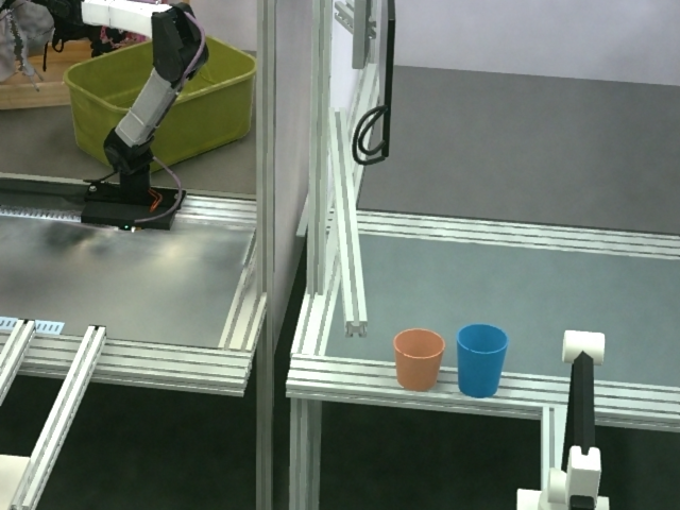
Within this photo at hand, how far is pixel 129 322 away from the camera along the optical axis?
2.759 metres

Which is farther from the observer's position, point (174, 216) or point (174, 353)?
point (174, 216)

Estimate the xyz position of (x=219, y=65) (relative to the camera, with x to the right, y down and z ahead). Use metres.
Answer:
(-0.268, -0.422, 3.416)

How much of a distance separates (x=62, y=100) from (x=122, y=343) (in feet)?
3.170

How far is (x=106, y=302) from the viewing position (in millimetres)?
2813

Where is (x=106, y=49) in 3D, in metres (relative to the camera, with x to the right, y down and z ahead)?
(-0.523, -0.461, 3.442)

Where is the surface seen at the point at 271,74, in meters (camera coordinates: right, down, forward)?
(-0.117, -0.306, 2.610)

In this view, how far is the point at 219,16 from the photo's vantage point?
3.740 metres

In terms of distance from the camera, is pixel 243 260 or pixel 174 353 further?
pixel 243 260

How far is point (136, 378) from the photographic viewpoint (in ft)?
8.658

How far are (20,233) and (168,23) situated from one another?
527 mm

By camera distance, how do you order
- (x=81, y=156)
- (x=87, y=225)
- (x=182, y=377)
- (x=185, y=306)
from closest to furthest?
(x=182, y=377) → (x=185, y=306) → (x=87, y=225) → (x=81, y=156)

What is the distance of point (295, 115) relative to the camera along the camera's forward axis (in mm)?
2967

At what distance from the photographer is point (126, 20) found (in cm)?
288.7

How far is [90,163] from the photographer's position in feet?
10.688

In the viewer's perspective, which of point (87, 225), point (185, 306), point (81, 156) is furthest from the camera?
point (81, 156)

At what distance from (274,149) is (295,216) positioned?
0.423 meters

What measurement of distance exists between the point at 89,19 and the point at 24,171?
44.0 cm

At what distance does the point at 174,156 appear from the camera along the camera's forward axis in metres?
3.226

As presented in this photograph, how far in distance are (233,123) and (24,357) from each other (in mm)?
852

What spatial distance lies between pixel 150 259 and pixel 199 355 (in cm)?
33.9

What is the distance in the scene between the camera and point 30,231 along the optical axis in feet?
9.906

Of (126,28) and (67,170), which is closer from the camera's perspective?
(126,28)
